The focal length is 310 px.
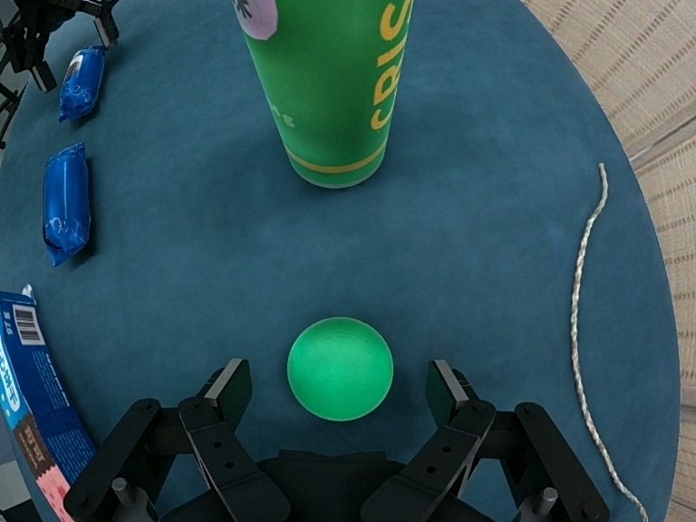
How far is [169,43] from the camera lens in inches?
8.81

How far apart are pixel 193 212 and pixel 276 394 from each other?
129 millimetres

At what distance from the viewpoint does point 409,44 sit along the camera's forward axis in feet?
0.704

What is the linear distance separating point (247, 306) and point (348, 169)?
99mm

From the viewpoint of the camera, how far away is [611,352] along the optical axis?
0.168 m

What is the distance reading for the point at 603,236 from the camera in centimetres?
18.4

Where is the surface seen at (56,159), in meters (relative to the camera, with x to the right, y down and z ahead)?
(-0.230, -0.080, 0.157)

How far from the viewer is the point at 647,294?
174 millimetres

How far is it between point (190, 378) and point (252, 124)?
0.178 meters

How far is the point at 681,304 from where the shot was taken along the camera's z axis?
0.973 ft

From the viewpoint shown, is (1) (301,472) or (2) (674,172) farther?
(2) (674,172)

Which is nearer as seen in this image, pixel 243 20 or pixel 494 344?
pixel 243 20

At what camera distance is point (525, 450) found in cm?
8.3

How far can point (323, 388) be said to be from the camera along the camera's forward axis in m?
0.121

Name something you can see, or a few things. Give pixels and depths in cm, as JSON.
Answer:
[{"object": "blue packet", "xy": [86, 81], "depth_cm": 18.4}, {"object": "green ball", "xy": [319, 365], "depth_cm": 12.3}, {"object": "beige cord", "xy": [589, 420], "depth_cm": 15.5}]

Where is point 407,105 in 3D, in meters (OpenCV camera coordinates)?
(0.043, -0.112, 0.202)

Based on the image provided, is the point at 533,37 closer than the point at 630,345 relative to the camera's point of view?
No

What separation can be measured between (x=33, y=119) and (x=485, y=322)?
21.18 inches
